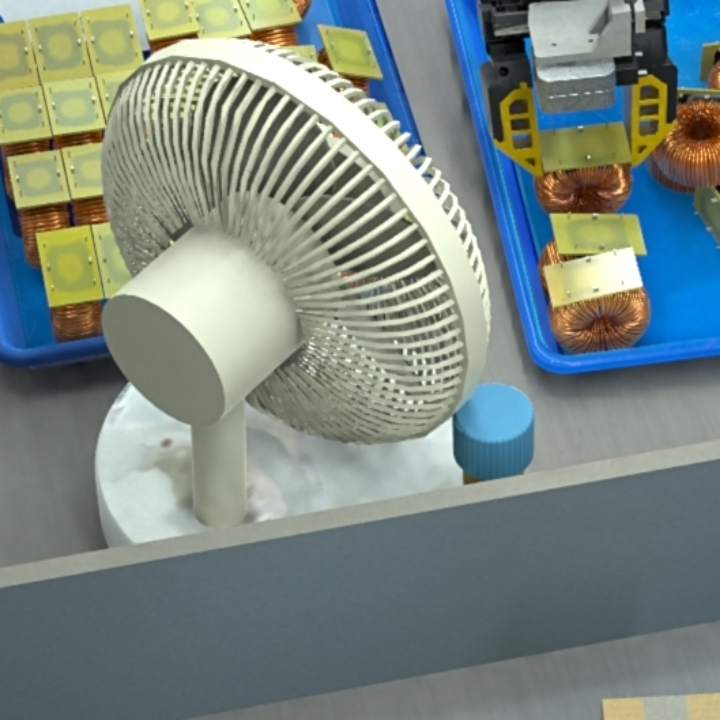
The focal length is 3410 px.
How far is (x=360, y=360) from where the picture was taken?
167.0cm

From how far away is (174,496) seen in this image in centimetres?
178.7

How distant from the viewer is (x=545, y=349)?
1.870 metres

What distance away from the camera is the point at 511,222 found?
6.353ft

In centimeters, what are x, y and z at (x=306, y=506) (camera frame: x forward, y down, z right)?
(177.9, 7.7, -2.8)

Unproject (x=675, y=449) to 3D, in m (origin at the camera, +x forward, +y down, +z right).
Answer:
(1.678, 0.044, 0.156)

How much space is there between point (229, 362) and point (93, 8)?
42.8 centimetres

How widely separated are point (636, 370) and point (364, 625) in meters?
0.269

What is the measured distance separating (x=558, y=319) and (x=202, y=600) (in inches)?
12.09

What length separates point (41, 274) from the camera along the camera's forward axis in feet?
6.399

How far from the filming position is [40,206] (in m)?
1.904

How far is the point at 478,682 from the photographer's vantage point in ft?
5.740

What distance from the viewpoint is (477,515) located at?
65.61 inches

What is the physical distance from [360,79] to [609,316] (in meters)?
0.221

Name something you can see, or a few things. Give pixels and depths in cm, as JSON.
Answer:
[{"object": "white desk fan", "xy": [240, 174], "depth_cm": 170.6}, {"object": "copper coil", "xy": [588, 306], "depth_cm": 186.1}]
